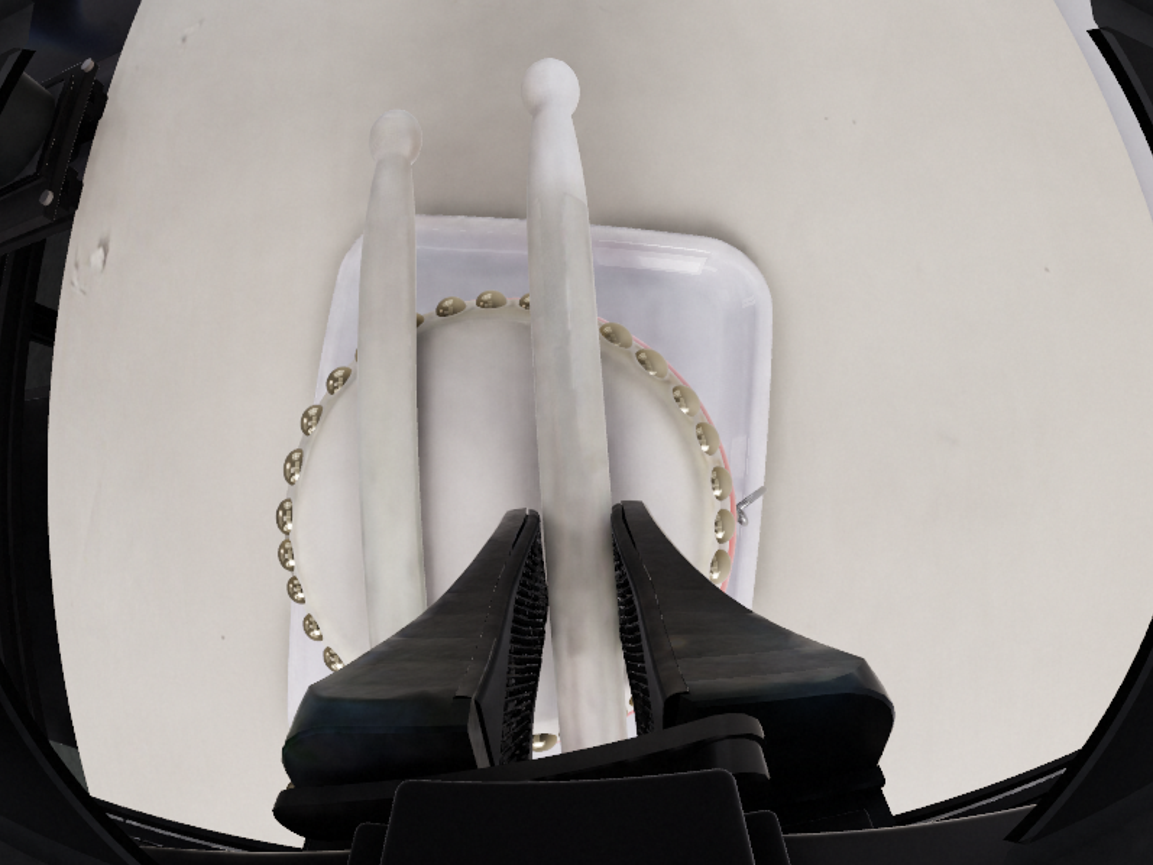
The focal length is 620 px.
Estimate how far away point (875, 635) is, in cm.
24.7
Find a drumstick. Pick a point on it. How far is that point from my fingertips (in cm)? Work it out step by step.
Where the fingertips would meet: at (578, 549), depth ≈ 12.8 cm
Drumstick: at (556, 207), depth ≈ 12.8 cm
Ahead = object depth − fingertip depth = 12.8 − 12.8 = 0.0 cm
Right of the fingertips ≈ -0.5 cm
Down from the fingertips ≈ -7.3 cm
Total distance = √(ahead² + right² + down²) = √(0.0² + (-0.5)² + (-7.3)²) = 7.3 cm
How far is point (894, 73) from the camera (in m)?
0.29
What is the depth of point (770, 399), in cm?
26.4
